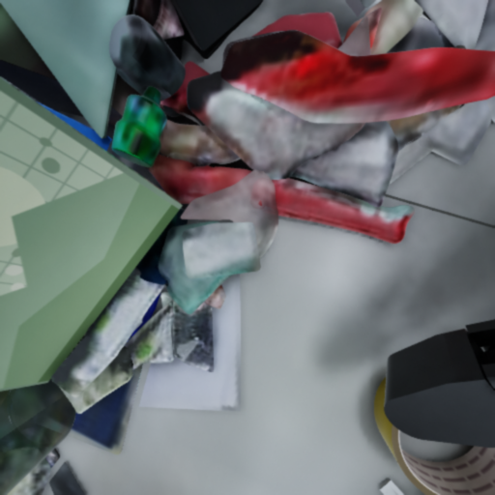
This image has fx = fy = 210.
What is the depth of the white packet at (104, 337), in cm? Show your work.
Physical size ≈ 12.0 cm
Opposite edges: (64, 391), (148, 281)
Size in the image = √((148 − 64)² + (391 − 281)²) = 138 px
Depth = focal length × physical size ÷ size in the image = 210 × 12.0 ÷ 138 = 18.3 cm
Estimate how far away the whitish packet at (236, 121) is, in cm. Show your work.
Physical size ≈ 11.2 cm
Opposite edges: (187, 104), (324, 153)
Size in the image = √((324 − 187)² + (153 − 104)²) = 145 px
Depth = focal length × physical size ÷ size in the image = 210 × 11.2 ÷ 145 = 16.2 cm
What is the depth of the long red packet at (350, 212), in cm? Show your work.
Physical size ≈ 10.8 cm
Opposite edges: (275, 196), (406, 225)
Size in the image = √((406 − 275)² + (225 − 196)²) = 134 px
Depth = focal length × physical size ÷ size in the image = 210 × 10.8 ÷ 134 = 16.9 cm
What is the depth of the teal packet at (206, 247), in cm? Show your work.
Physical size ≈ 11.9 cm
Opposite edges: (162, 276), (276, 202)
Size in the image = √((276 − 162)² + (276 − 202)²) = 136 px
Depth = focal length × physical size ÷ size in the image = 210 × 11.9 ÷ 136 = 18.4 cm
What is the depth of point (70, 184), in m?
0.125
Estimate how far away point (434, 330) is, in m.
0.180
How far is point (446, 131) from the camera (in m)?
0.182
